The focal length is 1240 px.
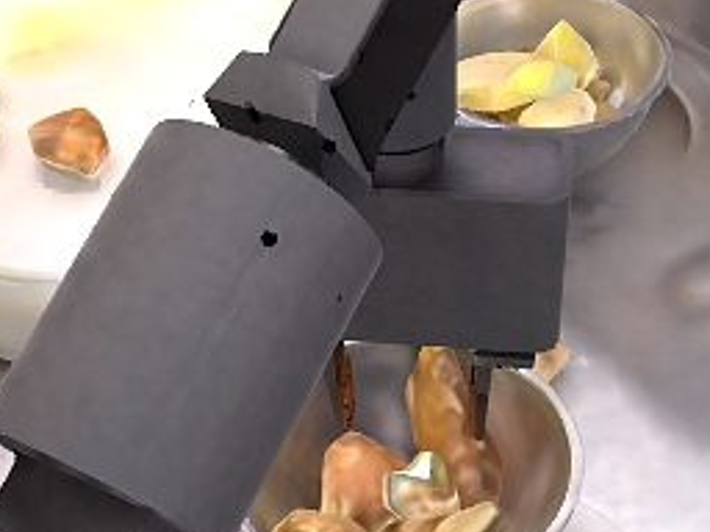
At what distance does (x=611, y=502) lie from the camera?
66.5 cm

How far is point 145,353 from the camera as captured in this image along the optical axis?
29.5 centimetres

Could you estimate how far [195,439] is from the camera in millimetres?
295

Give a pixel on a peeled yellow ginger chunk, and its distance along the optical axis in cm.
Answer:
[567,59], 86.5 cm

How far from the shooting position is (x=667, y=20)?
3.280ft

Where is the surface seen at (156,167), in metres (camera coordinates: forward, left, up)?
(0.319, 0.050, 0.024)

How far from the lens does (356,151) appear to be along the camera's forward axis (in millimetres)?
358

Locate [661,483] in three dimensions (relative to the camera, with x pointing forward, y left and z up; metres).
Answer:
(0.672, -0.170, -0.120)

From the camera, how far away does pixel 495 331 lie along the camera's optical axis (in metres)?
0.524

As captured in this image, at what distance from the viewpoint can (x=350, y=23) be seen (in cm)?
34.4

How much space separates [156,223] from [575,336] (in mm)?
490

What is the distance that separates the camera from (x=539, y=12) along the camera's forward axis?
92.8cm
